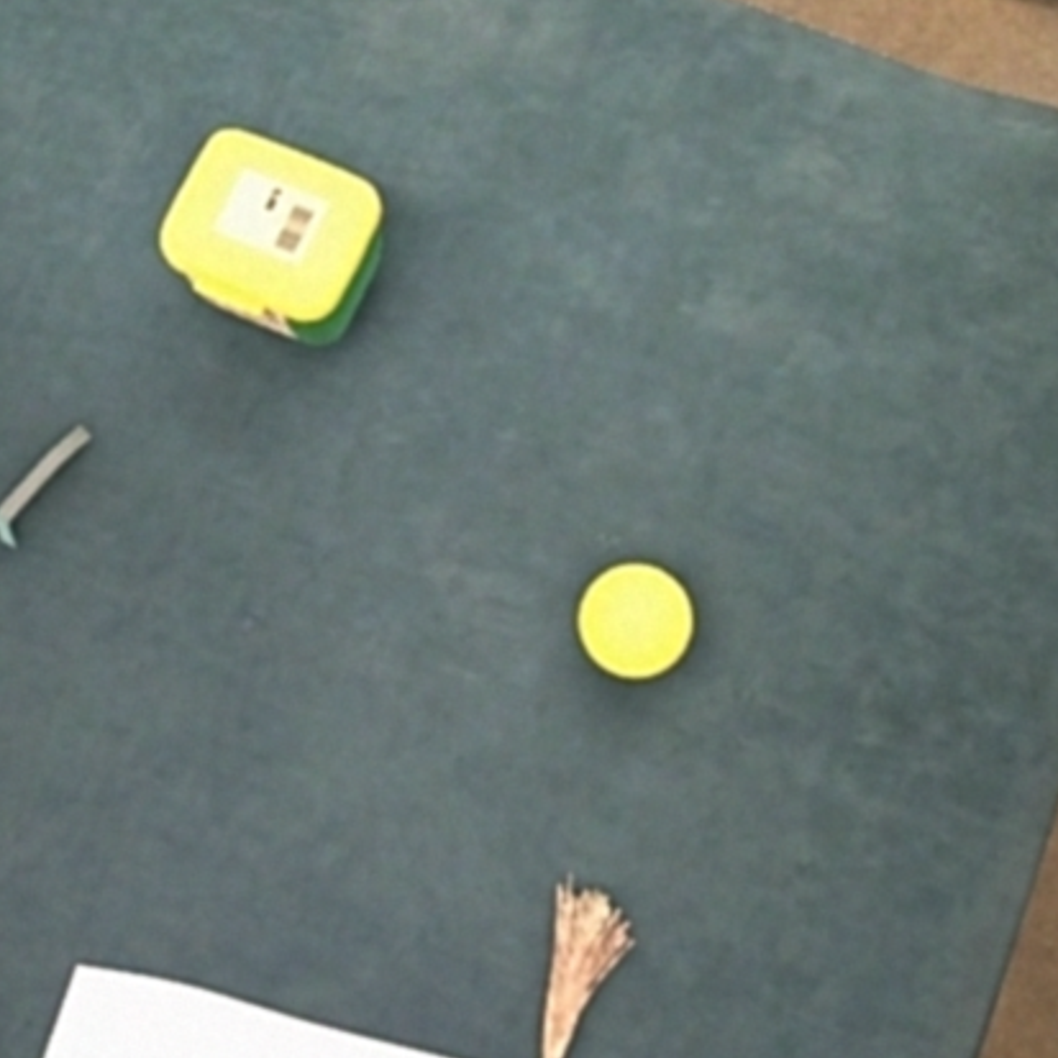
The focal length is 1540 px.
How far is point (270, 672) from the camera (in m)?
0.724
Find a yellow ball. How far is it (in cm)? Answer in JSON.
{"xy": [651, 636], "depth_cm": 67.3}
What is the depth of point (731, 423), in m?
0.745
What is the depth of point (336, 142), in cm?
79.3
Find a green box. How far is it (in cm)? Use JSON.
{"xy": [249, 198], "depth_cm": 71.2}
